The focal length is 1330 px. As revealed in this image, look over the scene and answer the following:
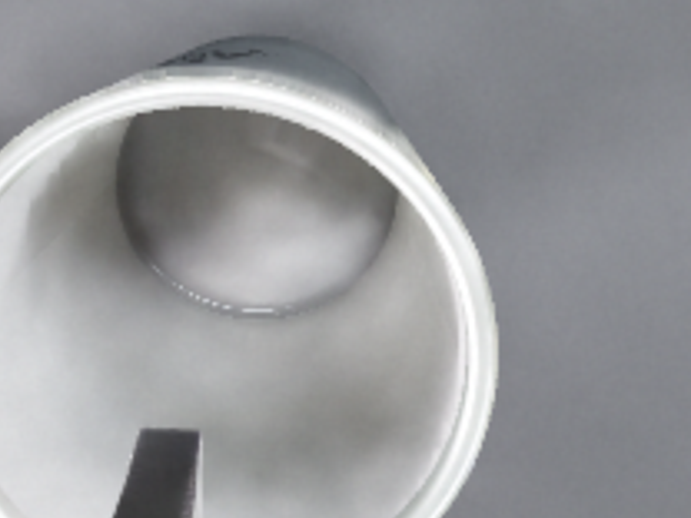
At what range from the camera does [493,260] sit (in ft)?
1.06

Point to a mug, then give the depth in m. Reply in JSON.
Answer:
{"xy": [230, 234], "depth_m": 0.312}

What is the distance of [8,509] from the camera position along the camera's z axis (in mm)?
204

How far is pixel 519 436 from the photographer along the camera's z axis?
1.100ft

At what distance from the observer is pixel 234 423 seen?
0.27 meters

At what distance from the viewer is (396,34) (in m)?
0.31

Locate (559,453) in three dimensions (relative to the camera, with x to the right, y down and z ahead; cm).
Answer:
(5.4, 4.9, 33.7)

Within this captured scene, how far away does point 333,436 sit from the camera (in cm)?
24.9

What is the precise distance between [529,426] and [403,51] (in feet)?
0.33

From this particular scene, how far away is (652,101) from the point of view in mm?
312

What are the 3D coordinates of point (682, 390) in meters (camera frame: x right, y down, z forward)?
(0.084, 0.033, 0.332)

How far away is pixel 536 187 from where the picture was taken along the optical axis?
12.50 inches
